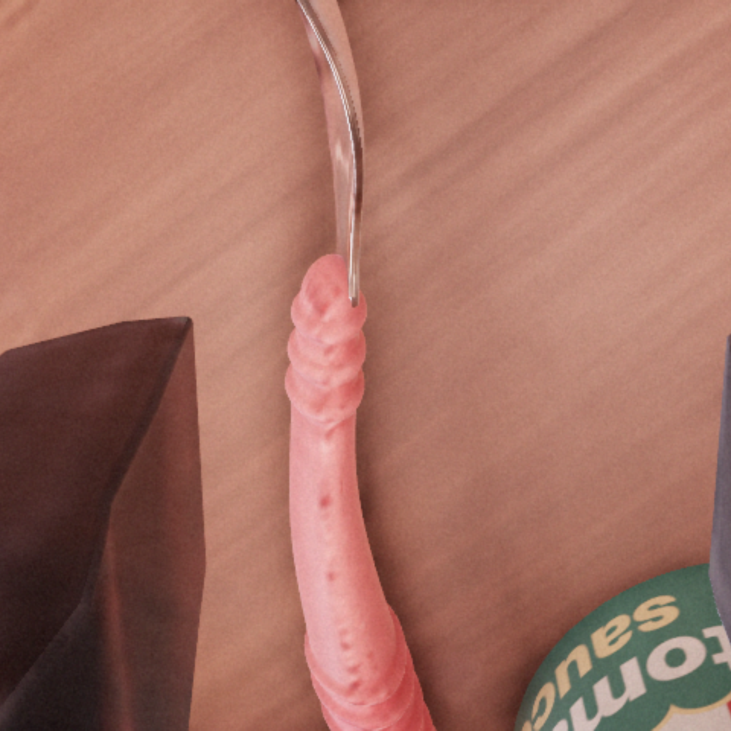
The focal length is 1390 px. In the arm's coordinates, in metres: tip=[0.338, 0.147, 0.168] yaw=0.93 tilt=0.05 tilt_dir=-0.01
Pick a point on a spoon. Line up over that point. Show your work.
Spoon: pixel (338, 648)
Going straight down, the gripper lands at: (414, 169)
Offset right in the picture ≈ -0.011 m
Offset up in the picture ≈ -0.054 m
Picture right, in the arm's axes = (cos(yaw), sin(yaw)) = (cos(0.93), sin(0.93)) = (0.598, 0.802)
Picture up, in the arm's axes = (-sin(yaw), cos(yaw)) = (-0.802, 0.598)
Move = offset right × picture right + offset up × picture up = -0.011 × (0.598, 0.802) + (-0.054) × (-0.802, 0.598) = (0.037, -0.041) m
New position = tip + move = (0.338, 0.147) + (0.037, -0.041) = (0.375, 0.106) m
Length of the move = √(0.037² + (-0.041)²) = 0.055 m
Lined up before the move (within 0.02 m)? 0.055 ≥ 0.02, so no
